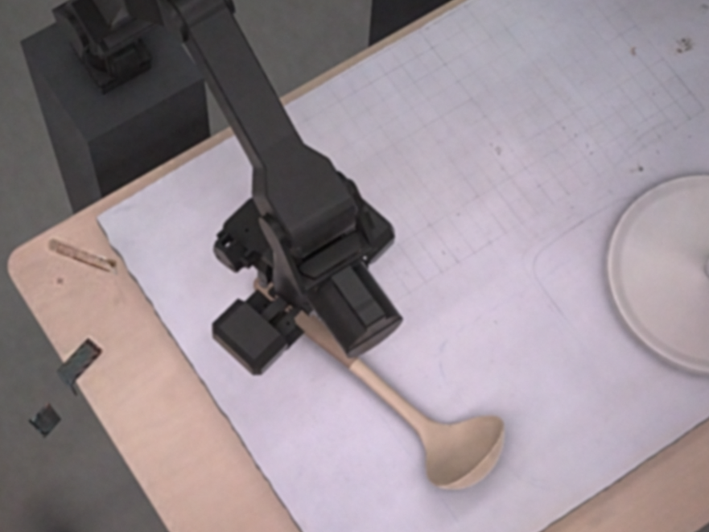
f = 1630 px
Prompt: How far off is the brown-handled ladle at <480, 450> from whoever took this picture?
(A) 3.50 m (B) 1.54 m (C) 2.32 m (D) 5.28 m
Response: B

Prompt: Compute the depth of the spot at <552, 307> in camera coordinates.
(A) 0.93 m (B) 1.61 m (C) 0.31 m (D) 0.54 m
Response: B

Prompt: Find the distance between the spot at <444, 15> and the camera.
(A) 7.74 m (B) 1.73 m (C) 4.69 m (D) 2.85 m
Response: B

